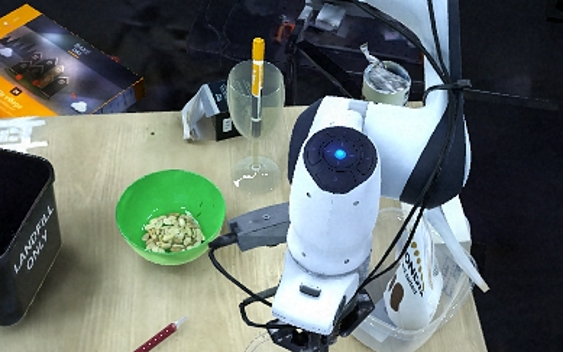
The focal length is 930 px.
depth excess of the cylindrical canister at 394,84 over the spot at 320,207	0.5 m.
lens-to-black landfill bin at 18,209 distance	1.4 m.
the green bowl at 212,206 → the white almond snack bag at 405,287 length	0.3 m.
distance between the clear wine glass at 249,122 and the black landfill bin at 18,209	0.4 m.
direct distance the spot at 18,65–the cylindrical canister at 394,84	0.8 m.
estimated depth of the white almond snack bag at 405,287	1.2 m.
